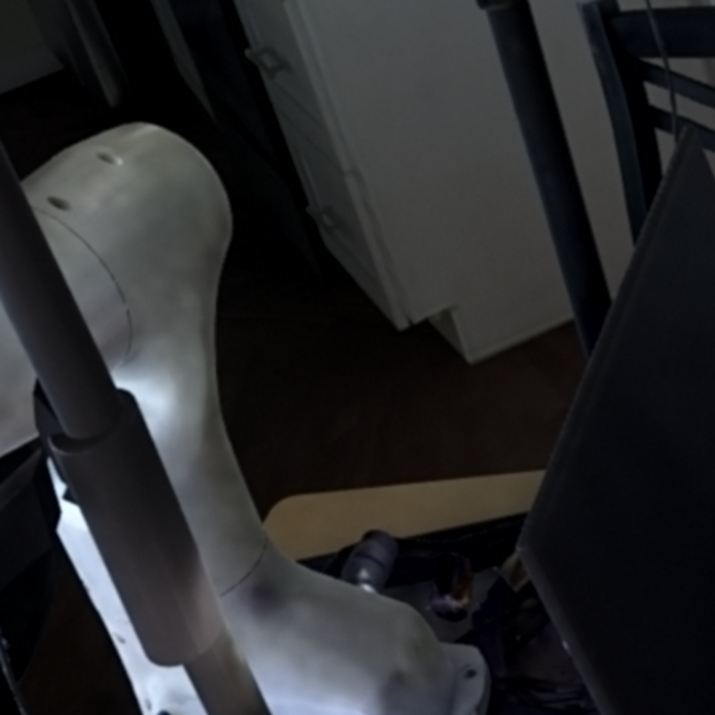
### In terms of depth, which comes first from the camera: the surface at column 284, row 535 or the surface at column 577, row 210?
The surface at column 577, row 210

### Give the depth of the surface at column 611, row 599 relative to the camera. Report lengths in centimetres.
Approximately 86 centimeters

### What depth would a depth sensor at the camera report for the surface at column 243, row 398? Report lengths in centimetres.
Approximately 343 centimeters

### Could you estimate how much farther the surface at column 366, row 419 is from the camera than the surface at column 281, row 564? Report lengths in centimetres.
Approximately 205 centimeters

